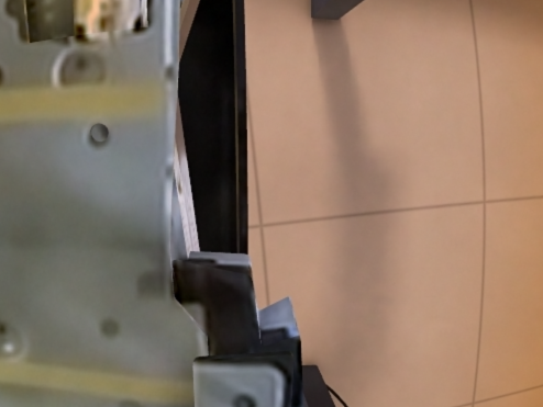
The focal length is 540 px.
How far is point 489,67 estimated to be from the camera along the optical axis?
888 millimetres

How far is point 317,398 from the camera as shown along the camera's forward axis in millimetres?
780

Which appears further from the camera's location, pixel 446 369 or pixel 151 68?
pixel 446 369

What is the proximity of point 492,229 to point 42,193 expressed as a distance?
3.149 ft

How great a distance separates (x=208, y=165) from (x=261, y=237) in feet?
2.253

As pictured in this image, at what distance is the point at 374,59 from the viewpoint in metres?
0.849

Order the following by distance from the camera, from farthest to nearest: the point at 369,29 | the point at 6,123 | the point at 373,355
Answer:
the point at 373,355
the point at 369,29
the point at 6,123

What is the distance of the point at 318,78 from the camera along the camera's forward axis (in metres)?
0.838

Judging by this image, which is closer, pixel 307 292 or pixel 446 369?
pixel 307 292

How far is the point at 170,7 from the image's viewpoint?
0.082m

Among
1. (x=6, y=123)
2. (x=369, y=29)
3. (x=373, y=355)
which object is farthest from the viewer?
(x=373, y=355)

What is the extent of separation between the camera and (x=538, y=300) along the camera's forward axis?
0.979m

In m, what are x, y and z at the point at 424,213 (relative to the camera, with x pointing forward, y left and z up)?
(0.904, -0.264, -0.012)

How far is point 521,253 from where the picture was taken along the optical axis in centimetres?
95.5

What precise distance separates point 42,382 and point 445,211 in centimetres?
89.0

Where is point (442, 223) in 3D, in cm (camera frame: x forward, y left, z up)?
(91.3, -30.0, -2.8)

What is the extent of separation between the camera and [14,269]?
0.088 m

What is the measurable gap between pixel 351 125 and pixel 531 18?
0.425 metres

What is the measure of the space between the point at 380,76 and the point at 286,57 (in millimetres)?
158

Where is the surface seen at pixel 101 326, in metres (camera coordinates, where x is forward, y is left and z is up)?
(0.091, 0.030, -0.022)

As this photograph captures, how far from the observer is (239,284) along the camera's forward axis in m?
0.095

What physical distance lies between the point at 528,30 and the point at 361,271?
549mm
